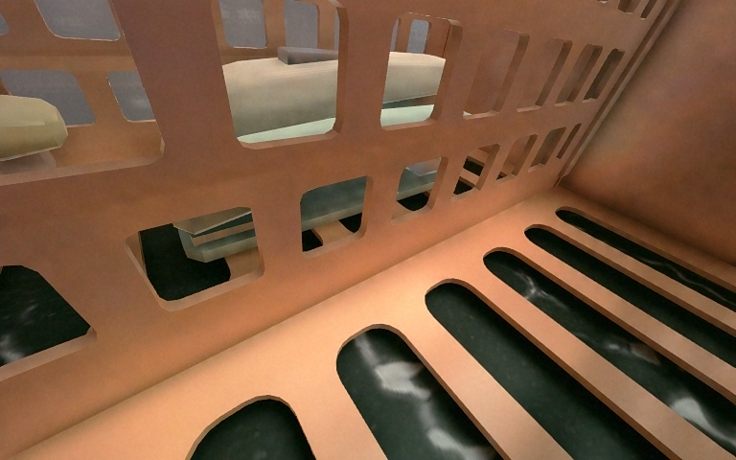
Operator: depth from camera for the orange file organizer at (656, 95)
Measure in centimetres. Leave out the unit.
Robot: 8.9
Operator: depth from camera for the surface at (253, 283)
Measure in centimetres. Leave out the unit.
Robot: 4.3
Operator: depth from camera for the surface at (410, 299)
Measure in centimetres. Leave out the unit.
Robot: 6.2
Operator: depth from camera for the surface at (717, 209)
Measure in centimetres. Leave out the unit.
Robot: 8.7
